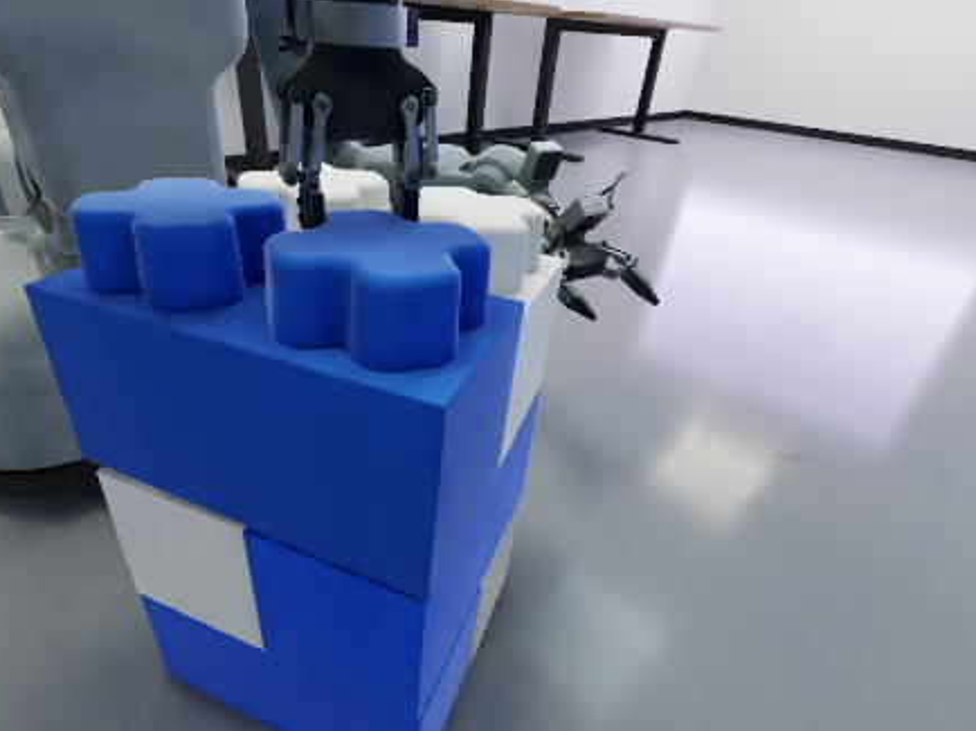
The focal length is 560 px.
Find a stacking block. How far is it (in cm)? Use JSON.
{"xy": [340, 419], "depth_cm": 32.0}
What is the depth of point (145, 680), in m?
0.62
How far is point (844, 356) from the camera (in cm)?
138.9
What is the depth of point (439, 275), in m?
0.29
